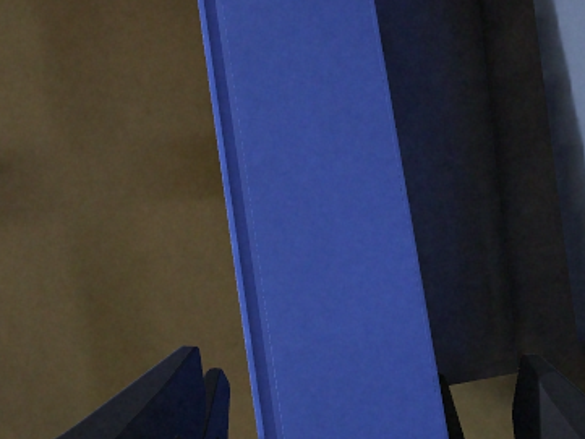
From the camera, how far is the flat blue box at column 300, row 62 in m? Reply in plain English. Close to 0.095 m.
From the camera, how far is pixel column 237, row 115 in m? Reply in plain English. Close to 0.093 m.
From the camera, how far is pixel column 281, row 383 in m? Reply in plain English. Close to 0.088 m.
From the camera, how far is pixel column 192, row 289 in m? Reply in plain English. Close to 0.454 m.
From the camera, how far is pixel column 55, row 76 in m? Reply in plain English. Close to 0.457 m.
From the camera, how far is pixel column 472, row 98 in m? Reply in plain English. Close to 0.169 m.
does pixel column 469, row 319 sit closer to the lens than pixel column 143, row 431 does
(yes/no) No.
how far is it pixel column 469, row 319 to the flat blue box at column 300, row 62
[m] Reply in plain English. Straight line: 0.102 m.
